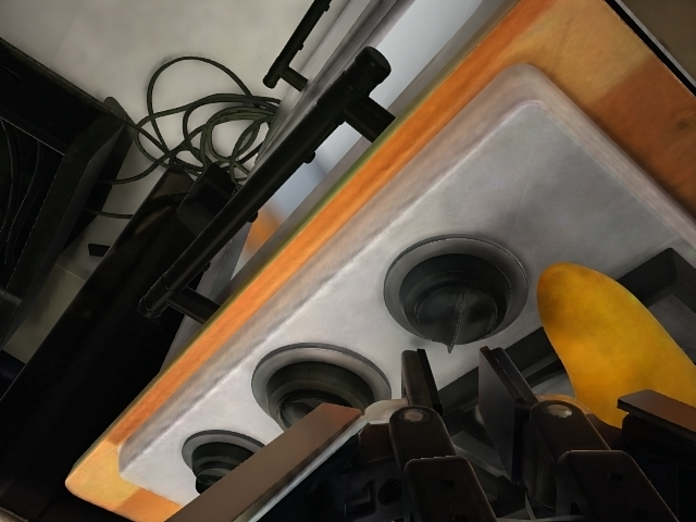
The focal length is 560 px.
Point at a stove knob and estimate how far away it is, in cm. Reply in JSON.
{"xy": [460, 317], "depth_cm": 17.8}
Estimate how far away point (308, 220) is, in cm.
20.8
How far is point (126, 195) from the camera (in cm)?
91.9
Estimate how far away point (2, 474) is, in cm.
48.9
